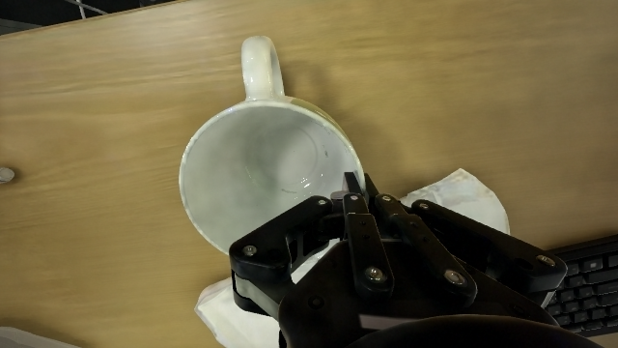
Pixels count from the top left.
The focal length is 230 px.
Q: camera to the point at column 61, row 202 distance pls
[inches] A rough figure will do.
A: 10
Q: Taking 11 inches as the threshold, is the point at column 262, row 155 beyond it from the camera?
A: No
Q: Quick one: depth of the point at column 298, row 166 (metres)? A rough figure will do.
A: 0.23
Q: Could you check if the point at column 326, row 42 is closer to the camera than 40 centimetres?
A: Yes
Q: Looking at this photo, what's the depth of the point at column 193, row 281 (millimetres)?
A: 304
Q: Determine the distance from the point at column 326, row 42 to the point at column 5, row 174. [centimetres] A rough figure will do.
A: 34
